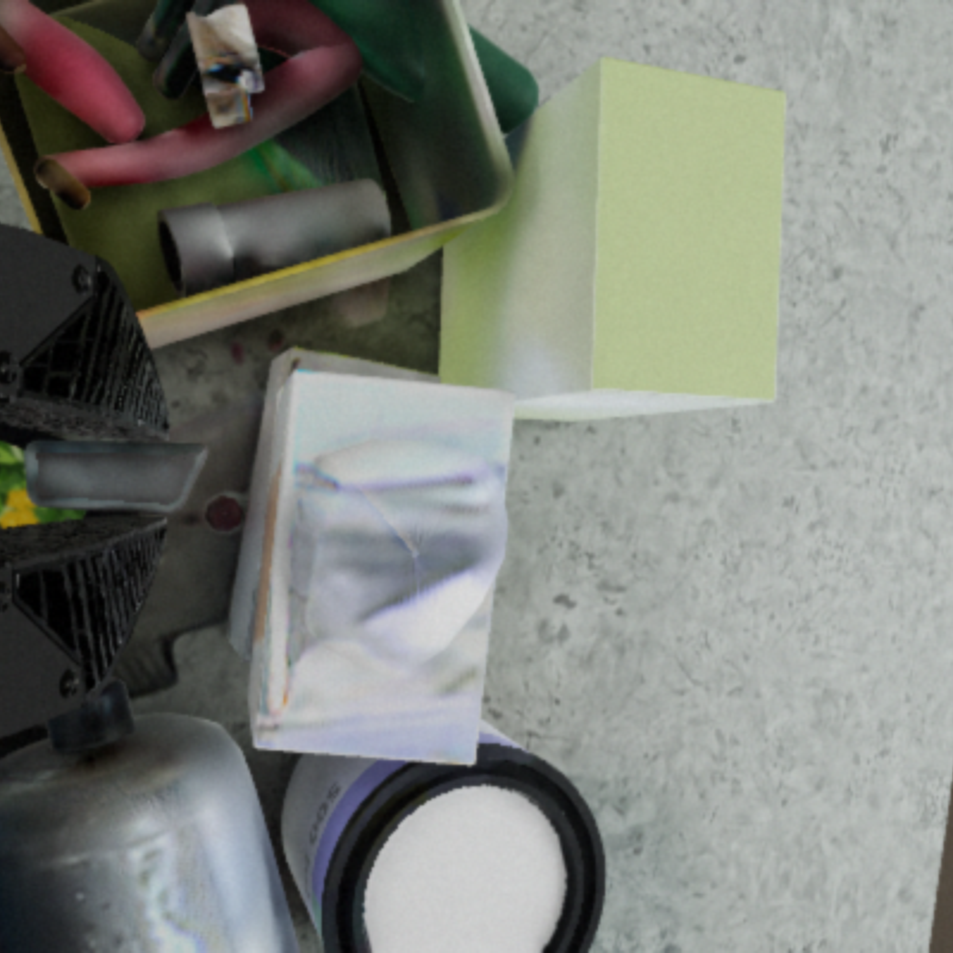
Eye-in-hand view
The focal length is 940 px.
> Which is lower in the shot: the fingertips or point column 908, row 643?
point column 908, row 643
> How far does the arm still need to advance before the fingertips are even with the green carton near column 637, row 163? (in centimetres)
approx. 7cm
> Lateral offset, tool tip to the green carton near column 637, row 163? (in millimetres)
right 107mm
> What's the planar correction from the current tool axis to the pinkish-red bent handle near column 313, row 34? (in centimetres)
right 1cm, up 14cm
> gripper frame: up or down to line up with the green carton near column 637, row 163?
up
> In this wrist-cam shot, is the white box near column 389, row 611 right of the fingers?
yes
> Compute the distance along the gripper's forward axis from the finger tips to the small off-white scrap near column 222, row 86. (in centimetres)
approx. 7cm
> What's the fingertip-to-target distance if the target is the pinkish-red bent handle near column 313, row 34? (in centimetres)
approx. 17cm
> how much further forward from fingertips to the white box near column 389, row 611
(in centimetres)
approx. 5cm
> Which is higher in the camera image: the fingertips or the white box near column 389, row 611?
the fingertips
